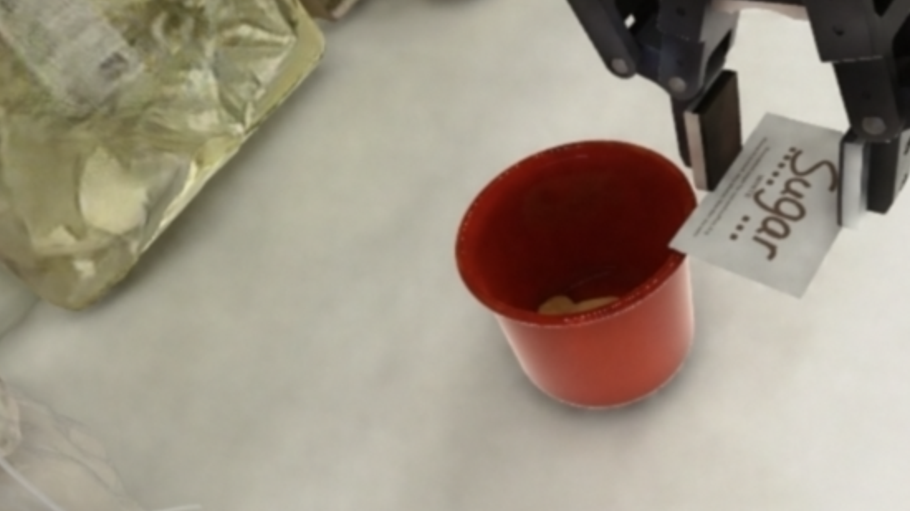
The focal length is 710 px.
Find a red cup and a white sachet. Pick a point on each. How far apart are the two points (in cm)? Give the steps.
Red cup: pixel (565, 225), depth ≈ 32.4 cm
White sachet: pixel (776, 186), depth ≈ 22.8 cm
Gap in the image plane ≈ 5.4 cm
Depth gap = 32.4 − 22.8 = 9.6 cm
Distance = √(gap in the image plane² + depth gap²) = √(5.4² + 9.6²) = 11.0 cm
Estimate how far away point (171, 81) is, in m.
0.47
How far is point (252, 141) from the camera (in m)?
0.53
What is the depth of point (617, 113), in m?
0.42
